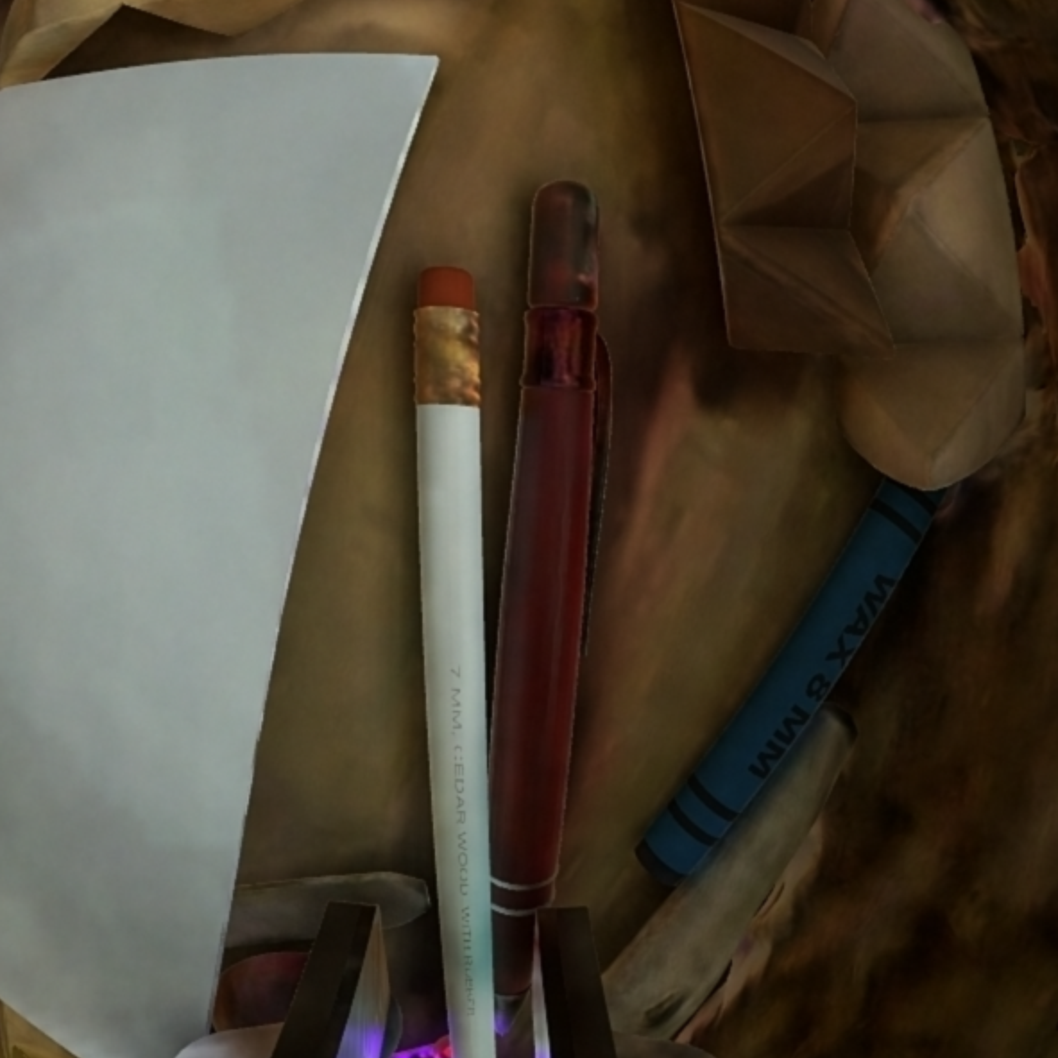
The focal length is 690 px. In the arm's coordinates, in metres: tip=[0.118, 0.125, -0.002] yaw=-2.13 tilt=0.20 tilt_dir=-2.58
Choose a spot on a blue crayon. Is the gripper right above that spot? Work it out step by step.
Blue crayon: pixel (853, 600)
Going straight down, the gripper lands at: (453, 929)
Gap right in the picture ≈ 0.060 m
Gap up in the picture ≈ 0.049 m
Picture right, in the arm's axes = (cos(yaw), sin(yaw)) = (cos(-2.13), sin(-2.13)) = (-0.531, -0.848)
Picture up, in the arm's axes = (-sin(yaw), cos(yaw)) = (0.848, -0.531)
Move = gap right × picture right + gap up × picture up = 0.060 × (-0.531, -0.848) + 0.049 × (0.848, -0.531) = (0.010, -0.077) m
Target = tip + move = (0.118, 0.125) + (0.010, -0.077) = (0.128, 0.048) m
Distance to move = √(0.010² + (-0.077)²) = 0.078 m
Lined up (within 0.02 m)? 0.078 ≥ 0.02, so no
